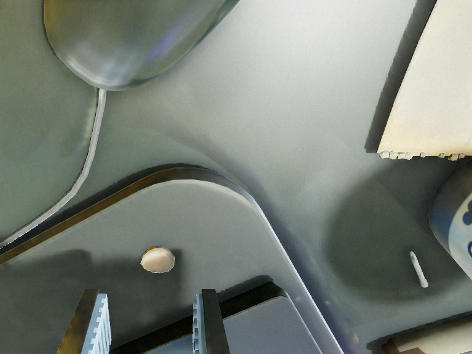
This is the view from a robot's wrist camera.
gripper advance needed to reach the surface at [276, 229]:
52 mm
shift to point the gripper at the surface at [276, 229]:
right: 56 mm / up: 5 mm
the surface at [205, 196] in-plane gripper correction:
right: 21 mm / up: 33 mm
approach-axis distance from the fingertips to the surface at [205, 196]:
32 mm
